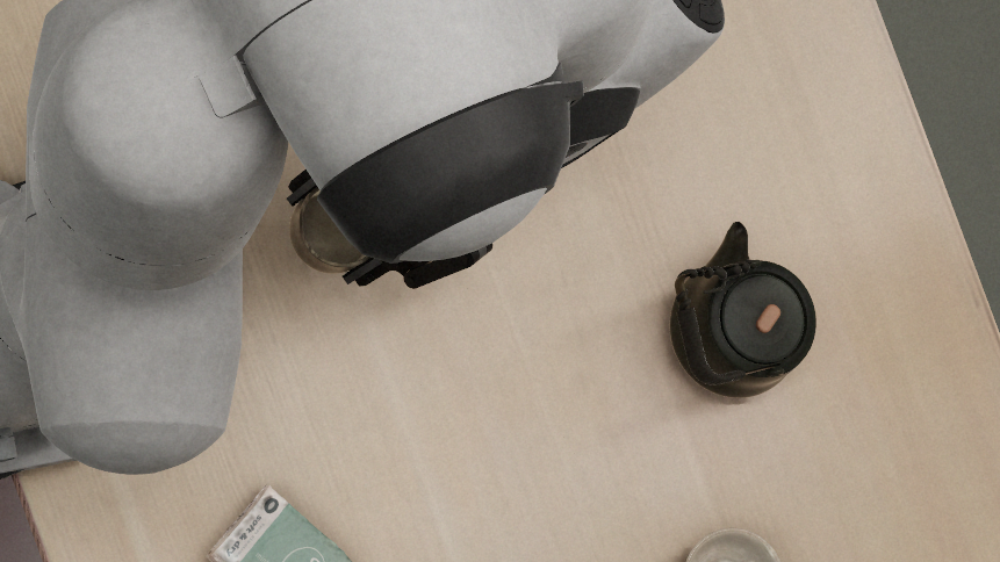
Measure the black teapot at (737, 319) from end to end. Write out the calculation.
Actual size ≈ 9.9 cm
Opposite edges: (686, 371), (788, 269)
Size in the image = √((788 − 686)² + (371 − 269)²) = 144 px
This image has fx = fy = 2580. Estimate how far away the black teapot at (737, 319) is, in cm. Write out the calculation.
Depth = focal length × actual size / size in the image = 2580 × 9.9 / 144 = 177.4 cm
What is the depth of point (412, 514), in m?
1.72
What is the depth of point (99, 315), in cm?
127.2
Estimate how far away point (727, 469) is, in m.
1.80
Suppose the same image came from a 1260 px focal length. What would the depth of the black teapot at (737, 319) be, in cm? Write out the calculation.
Depth = focal length × actual size / size in the image = 1260 × 9.9 / 144 = 86.6 cm
